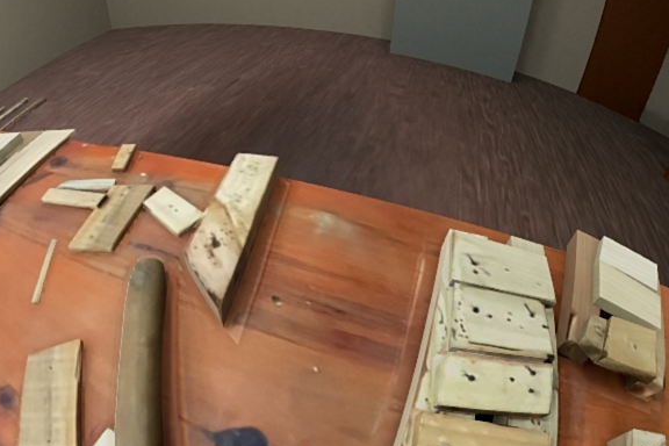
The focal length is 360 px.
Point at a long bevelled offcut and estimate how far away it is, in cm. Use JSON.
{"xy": [206, 258], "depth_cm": 29.6}
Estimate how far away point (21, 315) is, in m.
0.278
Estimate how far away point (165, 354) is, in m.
0.263
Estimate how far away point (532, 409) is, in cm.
19.4
